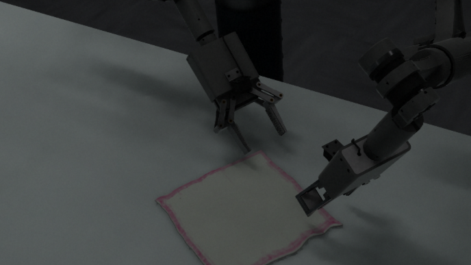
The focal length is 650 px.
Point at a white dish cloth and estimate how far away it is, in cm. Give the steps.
Location: (251, 229)
Edge pixels: (187, 245), (300, 186)
Size in pixels = √((300 − 187)² + (245 − 186)²) = 127 px
Actual size ≈ 22.0 cm
Depth = focal length × actual size / size in pixels = 650 × 22.0 / 127 = 112.6 cm
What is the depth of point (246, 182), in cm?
112.9
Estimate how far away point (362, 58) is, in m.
0.75
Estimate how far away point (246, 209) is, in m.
1.08
